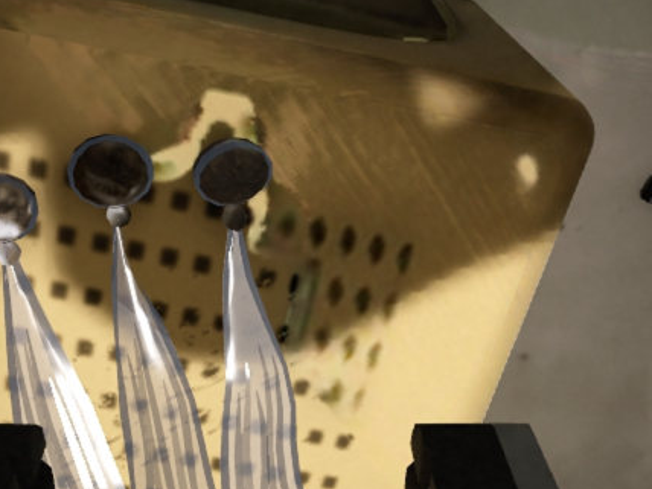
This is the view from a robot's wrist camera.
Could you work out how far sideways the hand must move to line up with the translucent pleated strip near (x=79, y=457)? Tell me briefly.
About 5.7 centimetres left.
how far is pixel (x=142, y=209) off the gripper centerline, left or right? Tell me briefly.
3.2 centimetres left.
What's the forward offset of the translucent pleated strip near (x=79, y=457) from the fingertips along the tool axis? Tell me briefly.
Around 10.3 centimetres to go.
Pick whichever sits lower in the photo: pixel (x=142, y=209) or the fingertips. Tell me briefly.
The fingertips are lower in the photo.
